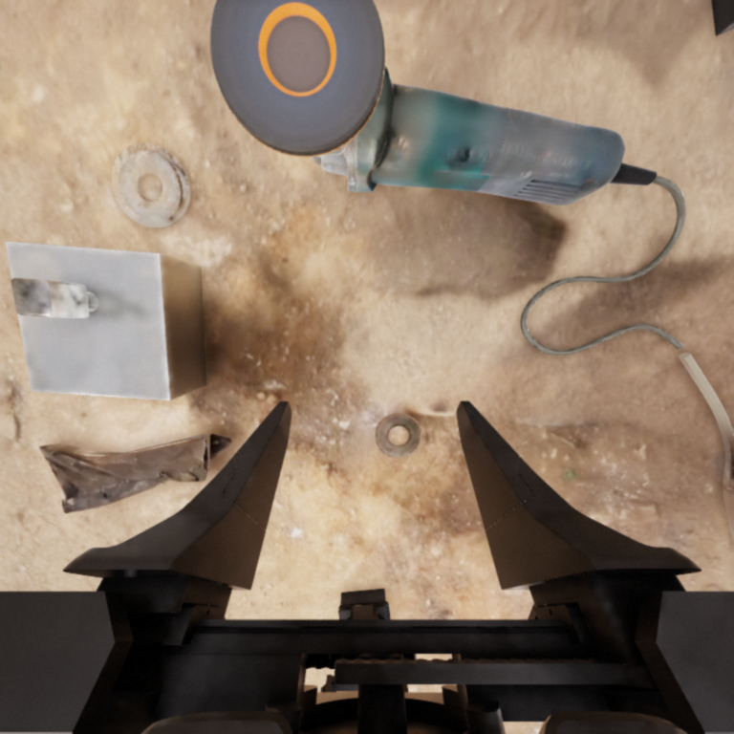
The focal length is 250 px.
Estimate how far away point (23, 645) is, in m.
0.051
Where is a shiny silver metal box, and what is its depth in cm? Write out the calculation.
Pixel: (120, 310)
Endpoints: (100, 396), (110, 249)
Apparent size = √((110 − 100)² + (396 − 249)²) = 147 px
True size ≈ 13.3 cm
Distance = focal length × true size ÷ apparent size = 250 × 13.3 ÷ 147 = 22.6 cm
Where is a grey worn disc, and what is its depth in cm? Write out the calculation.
Pixel: (172, 206)
Endpoints: (124, 212), (177, 159)
Apparent size = √((177 − 124)² + (212 − 159)²) = 75 px
True size ≈ 7.7 cm
Distance = focal length × true size ÷ apparent size = 250 × 7.7 ÷ 75 = 25.7 cm
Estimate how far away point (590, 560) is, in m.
0.062
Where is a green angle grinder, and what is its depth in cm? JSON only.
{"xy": [337, 86], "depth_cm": 16.0}
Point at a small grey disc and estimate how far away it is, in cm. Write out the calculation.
Pixel: (399, 451)
Endpoints: (375, 435), (421, 435)
Apparent size = 421 − 375 = 46 px
True size ≈ 5.5 cm
Distance = focal length × true size ÷ apparent size = 250 × 5.5 ÷ 46 = 29.9 cm
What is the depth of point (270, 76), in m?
0.159
